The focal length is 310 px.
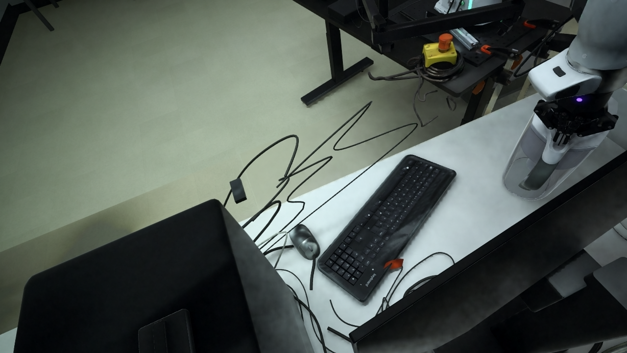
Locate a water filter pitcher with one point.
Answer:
[523,168]

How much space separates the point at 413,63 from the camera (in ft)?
3.452

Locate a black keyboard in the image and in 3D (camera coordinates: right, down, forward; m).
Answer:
(385, 224), at (0.193, 0.129, 0.839)

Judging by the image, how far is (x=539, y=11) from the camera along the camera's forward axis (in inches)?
44.52

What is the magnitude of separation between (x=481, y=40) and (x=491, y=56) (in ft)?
0.271

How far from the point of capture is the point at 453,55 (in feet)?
3.187

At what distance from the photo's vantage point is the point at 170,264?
35.1cm

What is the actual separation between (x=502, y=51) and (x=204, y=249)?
108.1 cm

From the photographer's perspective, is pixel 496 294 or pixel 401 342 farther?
pixel 496 294

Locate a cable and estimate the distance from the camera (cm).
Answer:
(334,133), 48.9 cm

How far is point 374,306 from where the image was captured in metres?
0.752

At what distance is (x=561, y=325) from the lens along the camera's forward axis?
1.481 feet

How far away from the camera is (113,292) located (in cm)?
34.3

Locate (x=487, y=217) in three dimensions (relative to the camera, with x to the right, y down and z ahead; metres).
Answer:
(0.466, 0.109, 0.834)

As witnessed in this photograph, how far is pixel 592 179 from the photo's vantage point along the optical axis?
307 millimetres

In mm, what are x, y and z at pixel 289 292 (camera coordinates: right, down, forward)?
(-56, 272, 728)

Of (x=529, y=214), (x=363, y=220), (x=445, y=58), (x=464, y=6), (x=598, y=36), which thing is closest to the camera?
(x=529, y=214)

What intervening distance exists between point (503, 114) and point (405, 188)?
448 mm

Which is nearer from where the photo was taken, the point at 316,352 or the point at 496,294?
the point at 496,294

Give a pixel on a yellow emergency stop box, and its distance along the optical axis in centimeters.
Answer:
(443, 55), 97.9 centimeters

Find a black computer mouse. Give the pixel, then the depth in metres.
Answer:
[299,239], 0.837 metres

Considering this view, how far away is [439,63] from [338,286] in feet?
2.467
